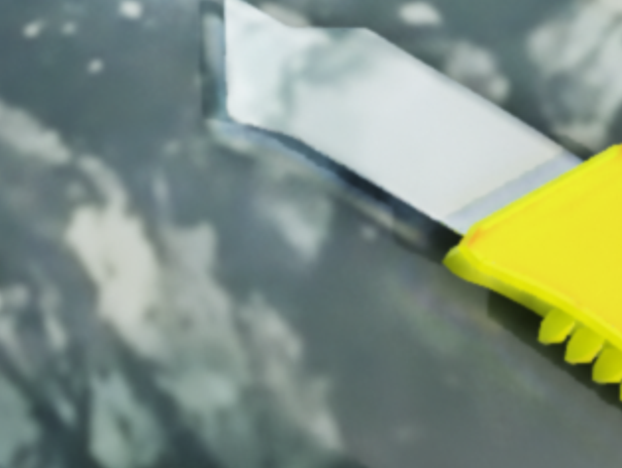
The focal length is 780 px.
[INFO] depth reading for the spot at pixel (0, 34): 11.9 centimetres.
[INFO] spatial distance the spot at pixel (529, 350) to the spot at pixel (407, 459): 2.5 centimetres.
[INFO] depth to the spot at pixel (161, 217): 11.7 centimetres.
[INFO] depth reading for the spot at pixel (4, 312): 11.0 centimetres.
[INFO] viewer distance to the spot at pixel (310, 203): 12.2 centimetres.
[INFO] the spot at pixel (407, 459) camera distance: 11.6 centimetres.
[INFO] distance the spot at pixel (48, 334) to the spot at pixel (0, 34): 4.9 centimetres.
